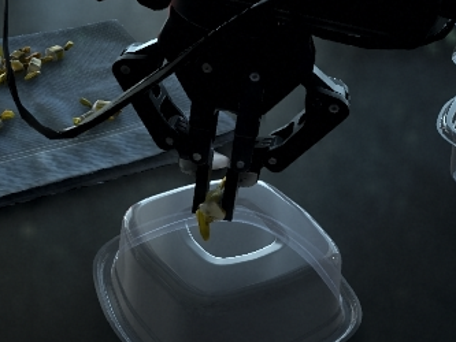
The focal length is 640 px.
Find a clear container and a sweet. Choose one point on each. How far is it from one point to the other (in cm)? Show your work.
Clear container: at (192, 315), depth ≈ 38.5 cm
Sweet: at (214, 201), depth ≈ 38.4 cm
Difference in the image plane ≈ 7.0 cm
Depth difference = 38.5 - 38.4 = 0.1 cm
Total distance = √(difference in the image plane² + depth difference²) = √(7.0² + 0.1²) = 7.0 cm
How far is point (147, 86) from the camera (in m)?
0.211
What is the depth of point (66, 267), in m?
0.485
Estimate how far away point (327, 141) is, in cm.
67.7
